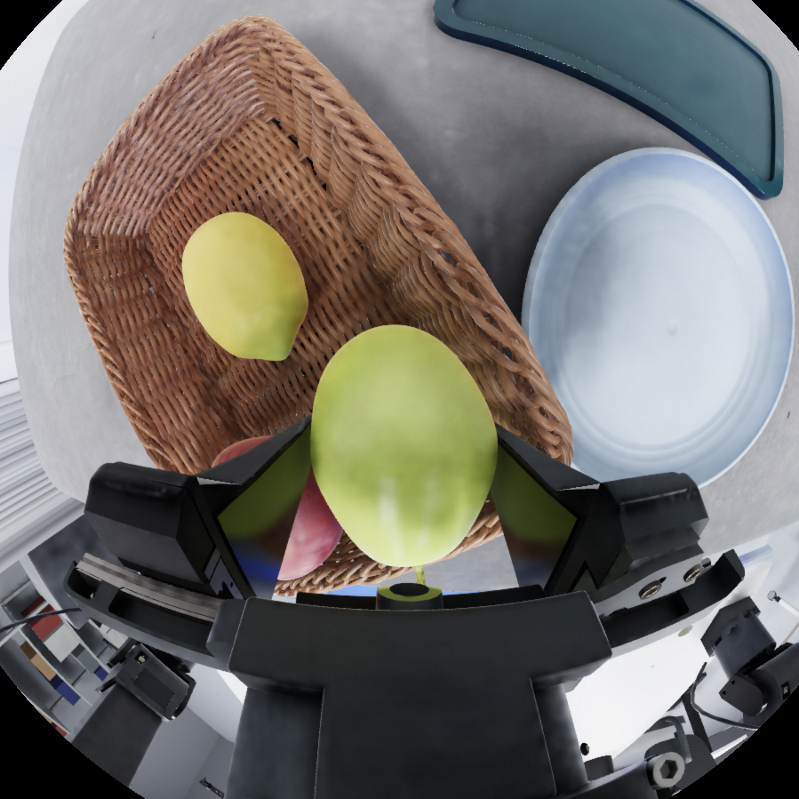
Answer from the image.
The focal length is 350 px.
**which way to nudge the arm for the yellow lemon at (260, 289), left or right**
left

**Advance the TCP 0.03 metres along its approach direction: would it remain short of the yellow lemon at (260, 289)? Answer yes or no.**
no

